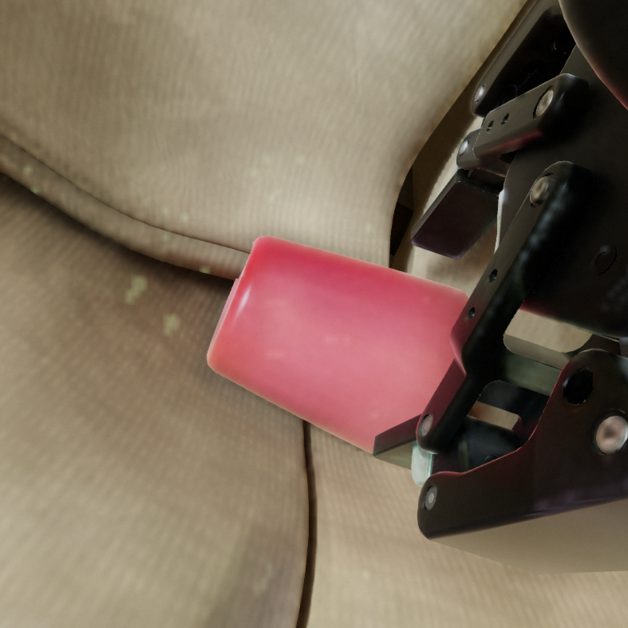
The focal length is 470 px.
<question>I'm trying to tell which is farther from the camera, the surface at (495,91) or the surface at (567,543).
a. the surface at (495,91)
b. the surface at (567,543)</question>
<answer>a</answer>
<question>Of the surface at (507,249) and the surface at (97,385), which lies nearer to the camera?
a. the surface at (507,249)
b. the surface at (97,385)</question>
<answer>a</answer>
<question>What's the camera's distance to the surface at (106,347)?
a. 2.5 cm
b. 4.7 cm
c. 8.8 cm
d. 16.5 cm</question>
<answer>d</answer>
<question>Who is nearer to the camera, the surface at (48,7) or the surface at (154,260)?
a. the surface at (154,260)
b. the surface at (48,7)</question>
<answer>b</answer>
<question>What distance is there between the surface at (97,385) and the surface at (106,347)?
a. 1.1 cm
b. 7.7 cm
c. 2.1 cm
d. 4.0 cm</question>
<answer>c</answer>
